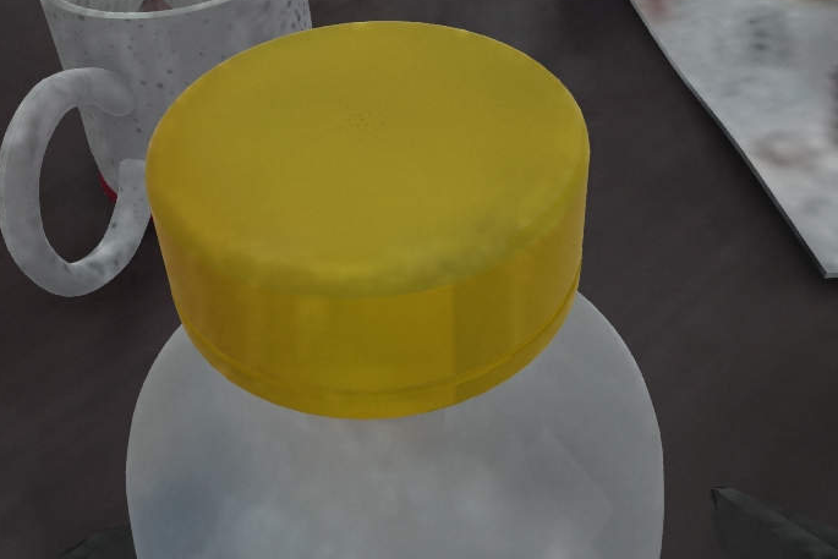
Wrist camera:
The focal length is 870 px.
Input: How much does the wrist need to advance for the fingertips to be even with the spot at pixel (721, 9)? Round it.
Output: 0.29 m
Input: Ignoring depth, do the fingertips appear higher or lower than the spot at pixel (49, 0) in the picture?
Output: lower
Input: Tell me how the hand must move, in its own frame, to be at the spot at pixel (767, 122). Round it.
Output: 0.14 m right / 0.06 m up / 0.22 m forward
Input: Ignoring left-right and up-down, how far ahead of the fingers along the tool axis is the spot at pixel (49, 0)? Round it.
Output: 0.16 m
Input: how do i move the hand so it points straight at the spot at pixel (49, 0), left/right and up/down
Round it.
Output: 0.11 m left / 0.10 m up
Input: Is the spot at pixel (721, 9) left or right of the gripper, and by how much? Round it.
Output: 0.15 m right
